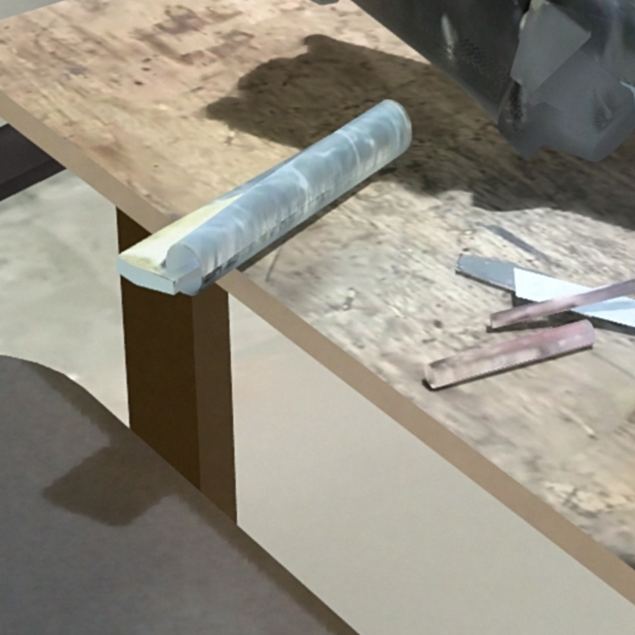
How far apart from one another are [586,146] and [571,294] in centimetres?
10.4

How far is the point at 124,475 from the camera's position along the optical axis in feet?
4.104

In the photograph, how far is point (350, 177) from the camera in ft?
4.031

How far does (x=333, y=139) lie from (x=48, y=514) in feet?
0.665

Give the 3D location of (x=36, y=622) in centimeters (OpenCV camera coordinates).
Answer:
(-11.5, 12.4, 116.4)

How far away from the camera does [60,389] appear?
1.310 metres

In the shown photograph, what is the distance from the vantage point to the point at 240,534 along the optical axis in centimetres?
121.2

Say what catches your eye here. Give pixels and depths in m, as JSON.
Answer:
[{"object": "thin pinkish-brown rod", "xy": [526, 311], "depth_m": 1.140}, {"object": "white flat blade", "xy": [629, 310], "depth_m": 1.147}]

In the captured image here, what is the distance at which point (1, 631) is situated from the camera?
1159mm

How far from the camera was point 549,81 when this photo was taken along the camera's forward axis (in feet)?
3.949

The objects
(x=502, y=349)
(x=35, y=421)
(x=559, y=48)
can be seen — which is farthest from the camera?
(x=35, y=421)

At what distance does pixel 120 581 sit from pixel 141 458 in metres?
0.089

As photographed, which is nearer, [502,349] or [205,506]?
[502,349]

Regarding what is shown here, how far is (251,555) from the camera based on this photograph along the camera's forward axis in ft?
3.935

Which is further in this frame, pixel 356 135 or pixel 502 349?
pixel 356 135

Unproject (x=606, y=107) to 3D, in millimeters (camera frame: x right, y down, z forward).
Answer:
(123, -89, 1207)

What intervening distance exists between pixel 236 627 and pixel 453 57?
0.264 meters

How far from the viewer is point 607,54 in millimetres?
1194
